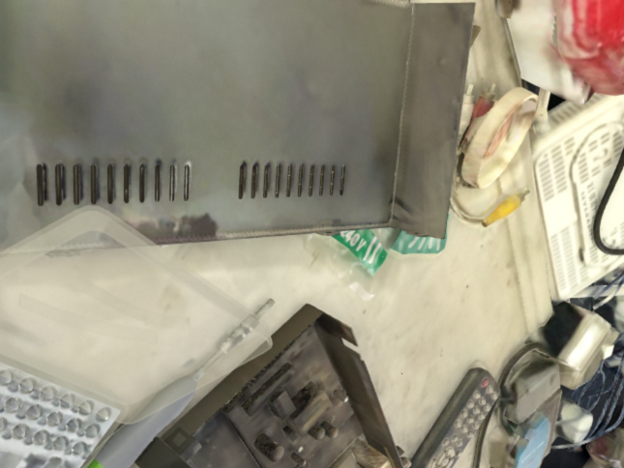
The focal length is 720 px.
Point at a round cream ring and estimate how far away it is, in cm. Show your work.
Position in the image: (502, 128)
Endpoints: (467, 182), (523, 88)
Apparent span = sqrt((523 - 467)^2 + (182 - 88)^2) = 109 px
Actual span ≈ 7.0 cm
Distance from the camera = focal length * actual span / apparent span = 720 * 7.0 / 109 = 46.2 cm
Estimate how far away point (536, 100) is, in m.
0.48
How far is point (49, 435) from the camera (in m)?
0.33
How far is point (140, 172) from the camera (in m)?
0.31
